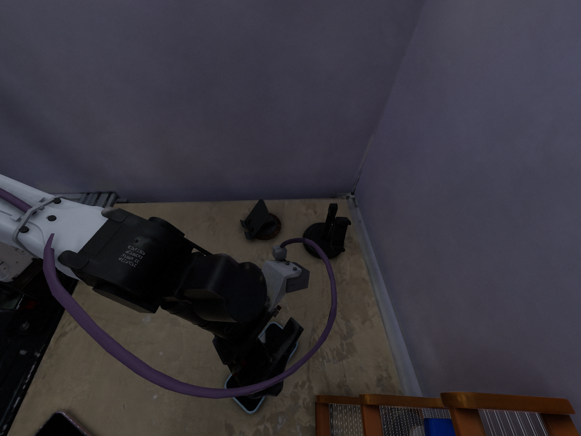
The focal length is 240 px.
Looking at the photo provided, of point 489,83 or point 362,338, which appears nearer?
point 489,83

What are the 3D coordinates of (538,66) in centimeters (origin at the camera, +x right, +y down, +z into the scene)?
(26.4, -16.1, 26.4)

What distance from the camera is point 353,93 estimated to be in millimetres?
552

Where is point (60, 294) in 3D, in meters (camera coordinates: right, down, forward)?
(-0.167, 0.055, 0.172)

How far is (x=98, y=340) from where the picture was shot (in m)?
0.169

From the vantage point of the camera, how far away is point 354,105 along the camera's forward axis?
1.886ft

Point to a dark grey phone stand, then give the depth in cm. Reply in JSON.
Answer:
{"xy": [266, 228], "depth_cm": 66.8}

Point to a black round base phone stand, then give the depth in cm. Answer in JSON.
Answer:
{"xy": [320, 231], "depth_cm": 66.4}

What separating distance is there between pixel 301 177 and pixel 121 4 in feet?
1.691

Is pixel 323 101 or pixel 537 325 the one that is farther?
pixel 323 101

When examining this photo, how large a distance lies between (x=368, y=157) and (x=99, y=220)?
2.086 feet

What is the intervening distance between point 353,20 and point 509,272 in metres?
0.476

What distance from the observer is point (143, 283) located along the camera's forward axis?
22.1 centimetres

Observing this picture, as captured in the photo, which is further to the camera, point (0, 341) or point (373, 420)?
point (0, 341)

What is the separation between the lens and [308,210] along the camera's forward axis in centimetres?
73.5

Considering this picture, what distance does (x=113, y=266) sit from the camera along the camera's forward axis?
0.687ft

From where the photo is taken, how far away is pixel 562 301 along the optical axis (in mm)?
249

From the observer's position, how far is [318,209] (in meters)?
0.739

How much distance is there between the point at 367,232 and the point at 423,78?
0.398 metres
